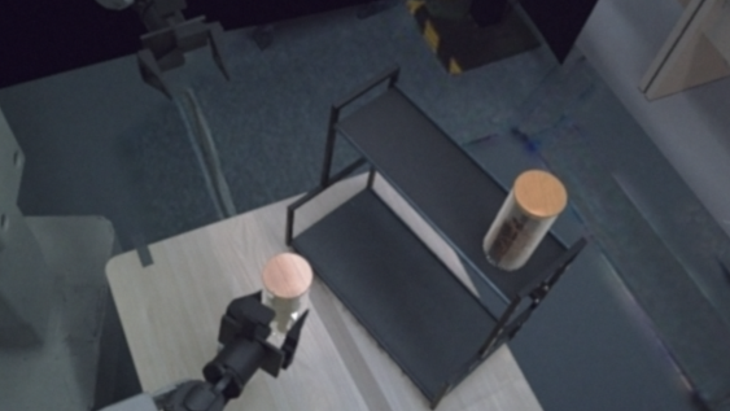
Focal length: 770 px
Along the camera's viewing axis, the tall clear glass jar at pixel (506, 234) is 3.3 feet out.
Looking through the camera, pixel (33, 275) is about 5.2 feet away.
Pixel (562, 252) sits 3.6 feet from the camera.
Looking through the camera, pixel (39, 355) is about 5.5 feet away.
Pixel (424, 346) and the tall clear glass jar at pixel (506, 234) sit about 1.3 feet from each other.
